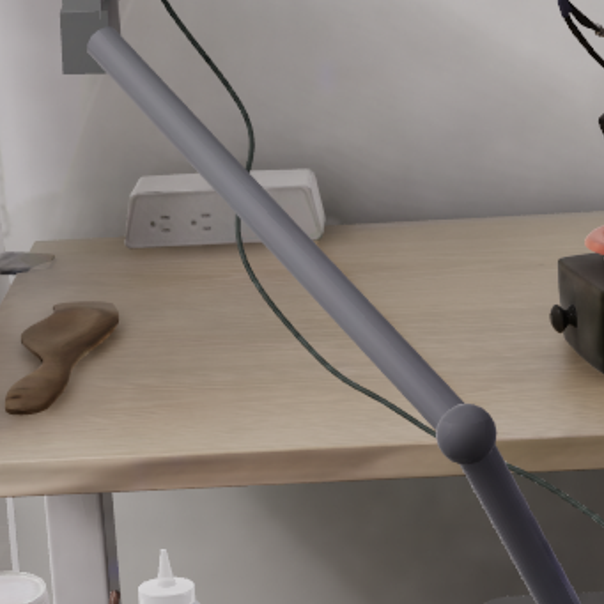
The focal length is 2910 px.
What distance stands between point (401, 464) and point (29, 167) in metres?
0.851

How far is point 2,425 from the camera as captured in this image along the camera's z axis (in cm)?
222.8

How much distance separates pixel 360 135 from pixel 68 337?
515 millimetres

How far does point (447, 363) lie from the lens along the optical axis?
2.323 meters

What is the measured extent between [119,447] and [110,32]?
44.0cm

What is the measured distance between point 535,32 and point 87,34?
1063mm

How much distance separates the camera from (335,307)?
1664 mm

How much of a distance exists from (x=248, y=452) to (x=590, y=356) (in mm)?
312

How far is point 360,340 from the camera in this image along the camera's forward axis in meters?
1.651

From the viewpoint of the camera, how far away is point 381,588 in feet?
9.709

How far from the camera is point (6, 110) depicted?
9.356 ft

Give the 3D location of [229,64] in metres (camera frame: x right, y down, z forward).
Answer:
(-0.071, -0.231, 2.834)

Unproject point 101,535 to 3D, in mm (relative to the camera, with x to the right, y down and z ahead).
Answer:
(-172, 201, 2498)

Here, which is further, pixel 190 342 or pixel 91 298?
pixel 91 298

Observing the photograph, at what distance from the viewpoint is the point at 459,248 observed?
2708 millimetres

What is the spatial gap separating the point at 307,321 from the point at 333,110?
1.360 feet

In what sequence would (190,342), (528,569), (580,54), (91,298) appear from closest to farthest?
(528,569) < (190,342) < (91,298) < (580,54)

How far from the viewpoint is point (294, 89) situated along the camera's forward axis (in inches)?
111.72

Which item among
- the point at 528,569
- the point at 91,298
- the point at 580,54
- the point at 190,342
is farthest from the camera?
the point at 580,54

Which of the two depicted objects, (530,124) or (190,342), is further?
(530,124)

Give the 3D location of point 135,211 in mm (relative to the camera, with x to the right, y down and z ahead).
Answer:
(-158, -86, 2770)

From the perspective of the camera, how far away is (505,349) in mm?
2354

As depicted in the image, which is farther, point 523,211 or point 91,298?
point 523,211
